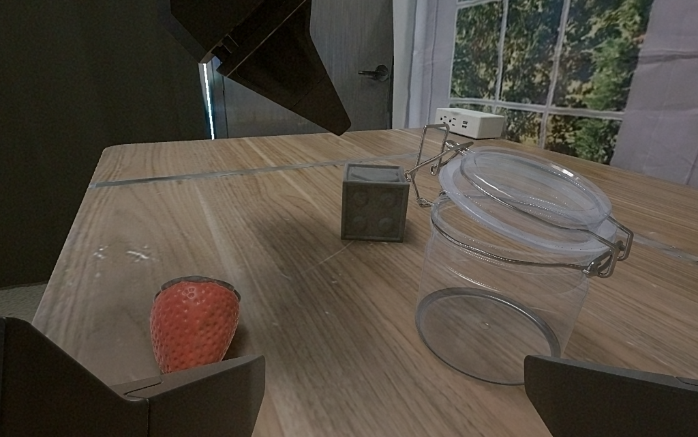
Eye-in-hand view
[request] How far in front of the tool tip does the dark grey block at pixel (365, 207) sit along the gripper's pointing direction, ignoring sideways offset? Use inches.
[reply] 7.7
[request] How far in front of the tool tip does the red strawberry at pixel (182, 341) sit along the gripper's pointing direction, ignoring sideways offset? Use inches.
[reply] 2.4
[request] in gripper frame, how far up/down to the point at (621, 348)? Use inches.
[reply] down 0.9
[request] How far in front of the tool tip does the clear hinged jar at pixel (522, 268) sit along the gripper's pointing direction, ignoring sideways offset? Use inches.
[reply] 1.8
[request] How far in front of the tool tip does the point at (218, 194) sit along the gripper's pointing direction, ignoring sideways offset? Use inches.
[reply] 11.6
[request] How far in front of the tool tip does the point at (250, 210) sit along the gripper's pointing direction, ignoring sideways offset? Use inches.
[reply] 10.2
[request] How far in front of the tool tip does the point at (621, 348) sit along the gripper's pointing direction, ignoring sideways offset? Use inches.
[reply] 4.2
